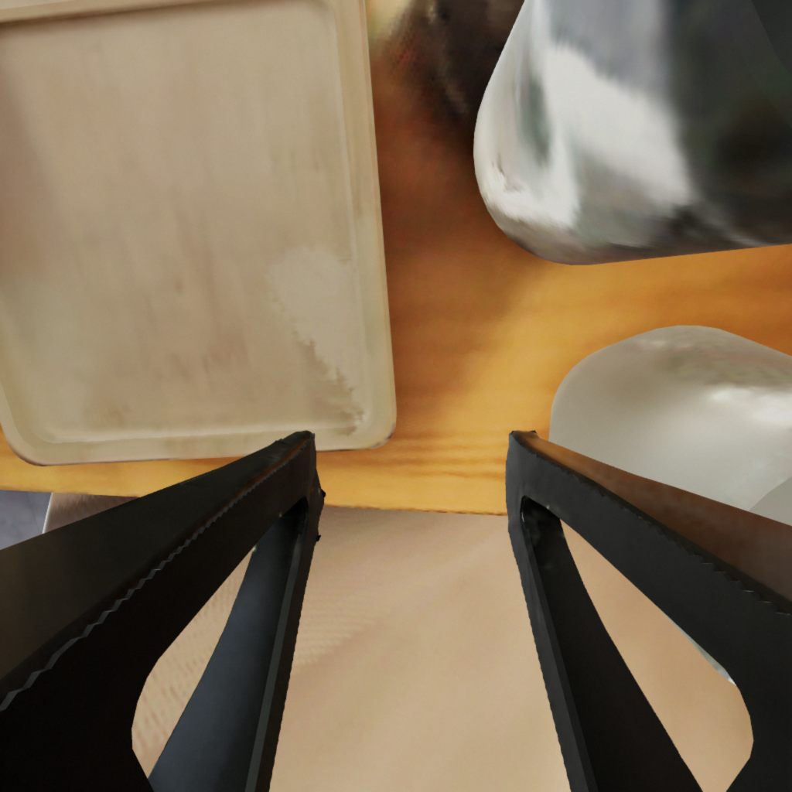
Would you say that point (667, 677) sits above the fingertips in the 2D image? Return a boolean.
False.

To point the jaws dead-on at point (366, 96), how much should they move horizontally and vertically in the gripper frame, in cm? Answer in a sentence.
The in-plane displacement from the gripper axis to point (366, 96) amounts to 1.5 centimeters to the left and 8.1 centimeters up.

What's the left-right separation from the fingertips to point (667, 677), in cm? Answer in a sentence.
Taken left-right from the claw, point (667, 677) is located 13.2 centimeters to the right.

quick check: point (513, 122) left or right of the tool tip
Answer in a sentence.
Horizontally, point (513, 122) is offset from the gripper to the right.

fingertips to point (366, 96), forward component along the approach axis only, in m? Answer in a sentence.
Only counting the approach direction, point (366, 96) is forward of the fingertip plane by 0.130 meters.

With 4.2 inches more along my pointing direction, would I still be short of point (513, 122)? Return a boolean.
false

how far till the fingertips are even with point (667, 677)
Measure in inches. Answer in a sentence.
The approach depth from the fingertips to point (667, 677) is about 2.3 inches.

